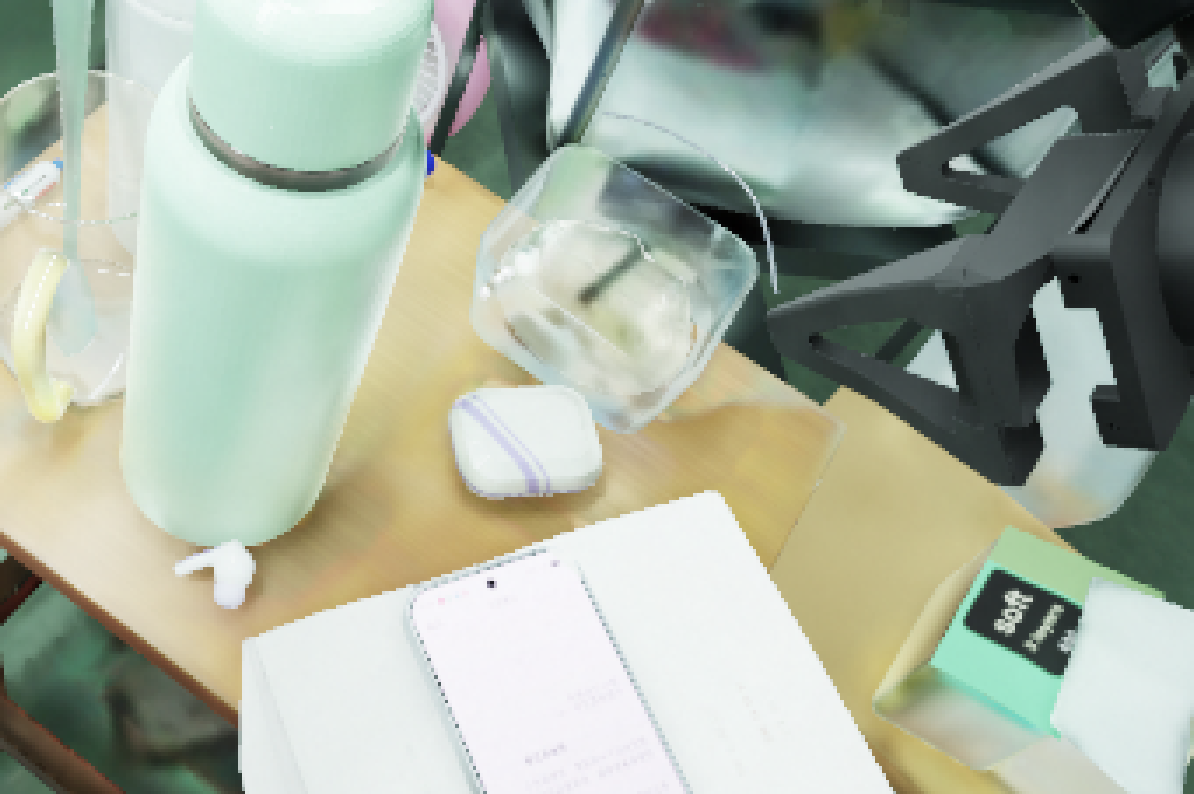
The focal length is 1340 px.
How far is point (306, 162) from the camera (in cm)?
35.2
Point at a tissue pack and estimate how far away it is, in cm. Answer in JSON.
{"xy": [978, 659], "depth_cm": 69.1}
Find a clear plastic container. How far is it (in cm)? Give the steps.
Location: (611, 309)
Opposite edges: (497, 216), (710, 358)
Size in pixels = sqrt((710 - 497)^2 + (358 - 216)^2) = 256 px
Physical size: about 11.0 cm
Depth = focal length * physical size / size in pixels = 1340 * 11.0 / 256 = 57.6 cm
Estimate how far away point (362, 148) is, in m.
0.355
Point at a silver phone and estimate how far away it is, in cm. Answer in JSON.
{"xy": [523, 697], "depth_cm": 48.5}
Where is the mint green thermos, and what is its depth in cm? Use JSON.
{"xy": [288, 260], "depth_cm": 36.8}
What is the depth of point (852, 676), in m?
0.756
